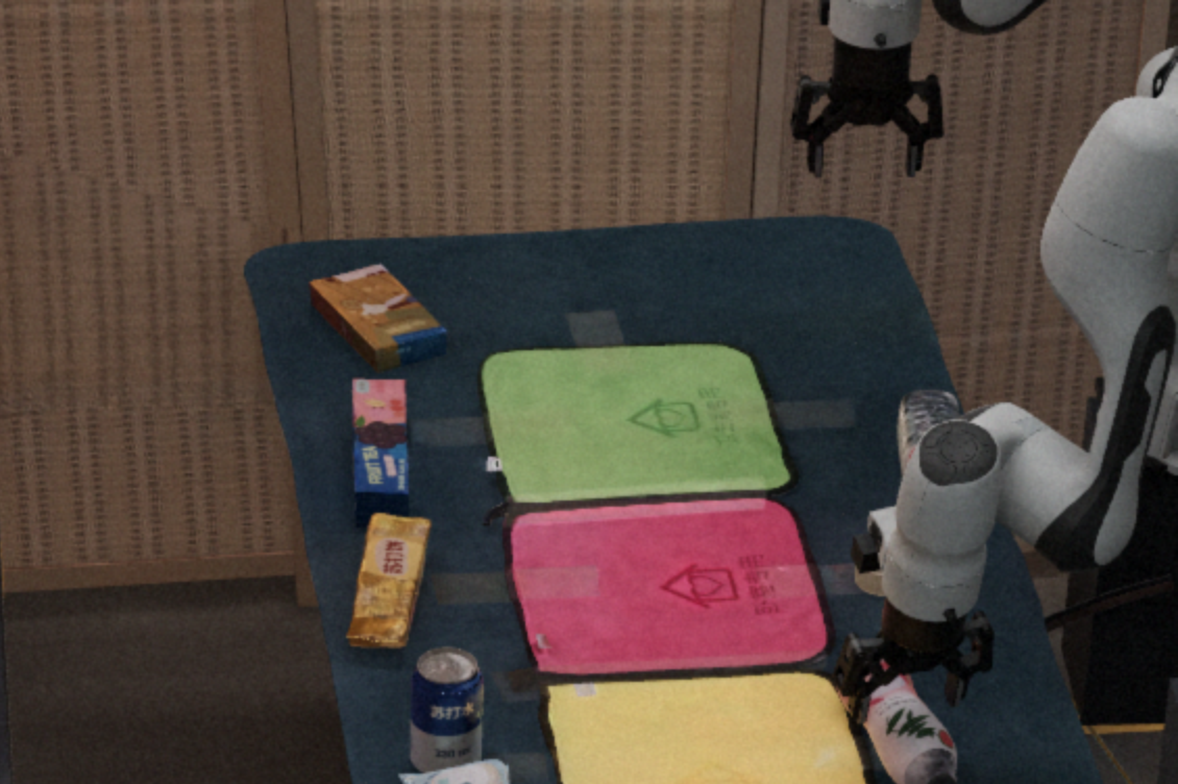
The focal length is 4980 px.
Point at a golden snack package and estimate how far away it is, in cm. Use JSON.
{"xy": [405, 561], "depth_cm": 478.7}
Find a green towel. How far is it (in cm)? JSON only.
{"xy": [709, 411], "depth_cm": 509.6}
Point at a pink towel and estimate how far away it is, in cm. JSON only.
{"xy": [709, 549], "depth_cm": 489.1}
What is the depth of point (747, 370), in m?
5.165
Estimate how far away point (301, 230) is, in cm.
573.7
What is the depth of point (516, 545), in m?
4.890
